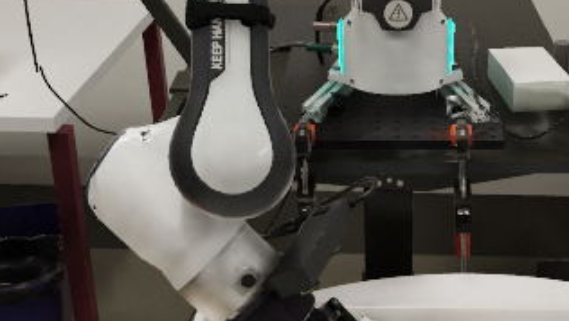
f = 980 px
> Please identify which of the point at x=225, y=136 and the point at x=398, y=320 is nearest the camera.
The point at x=225, y=136.
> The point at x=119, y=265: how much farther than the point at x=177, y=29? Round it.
Around 1.3 m, I think.
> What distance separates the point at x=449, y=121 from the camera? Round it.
About 1.3 m.
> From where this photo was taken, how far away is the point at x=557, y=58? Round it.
Depth: 1.5 m.
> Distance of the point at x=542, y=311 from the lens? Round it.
Maybe 1.1 m.
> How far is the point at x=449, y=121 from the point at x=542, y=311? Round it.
Estimated: 0.3 m.
